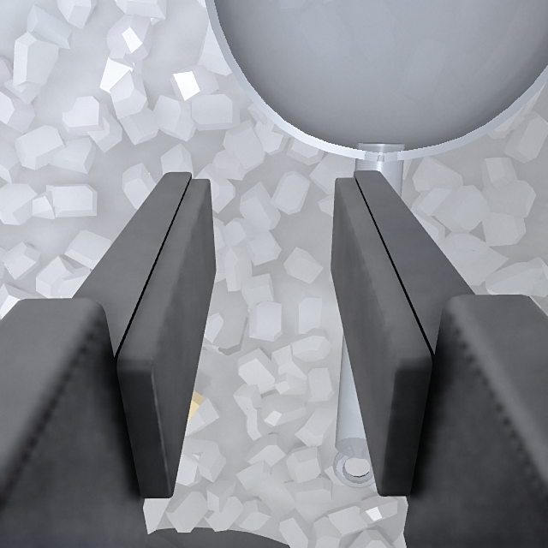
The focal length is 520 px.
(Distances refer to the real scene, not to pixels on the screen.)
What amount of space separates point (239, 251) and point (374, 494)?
0.093 meters

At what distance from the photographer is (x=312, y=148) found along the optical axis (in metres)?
0.156

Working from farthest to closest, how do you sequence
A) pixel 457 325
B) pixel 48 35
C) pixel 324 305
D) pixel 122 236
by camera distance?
1. pixel 324 305
2. pixel 48 35
3. pixel 122 236
4. pixel 457 325

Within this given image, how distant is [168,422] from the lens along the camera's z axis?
5.0 centimetres

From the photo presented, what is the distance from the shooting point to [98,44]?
147mm

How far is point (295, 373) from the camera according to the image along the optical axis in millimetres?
172

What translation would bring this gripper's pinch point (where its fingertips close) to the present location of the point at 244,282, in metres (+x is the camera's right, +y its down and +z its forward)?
(-0.009, 0.011, 0.079)

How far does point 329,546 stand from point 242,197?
4.64 inches

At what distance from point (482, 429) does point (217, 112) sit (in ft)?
0.449

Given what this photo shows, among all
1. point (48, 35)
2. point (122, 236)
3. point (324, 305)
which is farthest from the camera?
point (324, 305)

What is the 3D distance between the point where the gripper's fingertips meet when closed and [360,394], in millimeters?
37

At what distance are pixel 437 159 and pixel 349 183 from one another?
0.275 ft

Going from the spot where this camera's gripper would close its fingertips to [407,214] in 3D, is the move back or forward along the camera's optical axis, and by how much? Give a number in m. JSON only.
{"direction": "back", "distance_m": 0.020}

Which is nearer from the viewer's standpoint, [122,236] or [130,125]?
[122,236]

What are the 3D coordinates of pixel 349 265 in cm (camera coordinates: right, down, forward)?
(1.0, -0.1, 7.0)

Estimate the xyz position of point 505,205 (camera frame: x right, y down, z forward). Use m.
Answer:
(0.065, -0.019, 0.148)

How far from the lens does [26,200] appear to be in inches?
6.05

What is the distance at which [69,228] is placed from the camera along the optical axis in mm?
159

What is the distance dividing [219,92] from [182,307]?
11.3 cm

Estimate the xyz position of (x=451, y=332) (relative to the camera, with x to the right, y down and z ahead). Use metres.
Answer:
(0.013, 0.004, 0.039)

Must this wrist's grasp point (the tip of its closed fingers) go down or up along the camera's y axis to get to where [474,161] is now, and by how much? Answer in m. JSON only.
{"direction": "up", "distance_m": 0.025}

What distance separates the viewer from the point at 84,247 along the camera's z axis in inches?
6.19

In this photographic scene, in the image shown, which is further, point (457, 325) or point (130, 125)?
point (130, 125)

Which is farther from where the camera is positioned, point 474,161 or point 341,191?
point 474,161

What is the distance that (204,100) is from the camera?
153 mm

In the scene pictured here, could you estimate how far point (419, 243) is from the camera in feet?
0.203

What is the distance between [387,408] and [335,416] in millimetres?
133
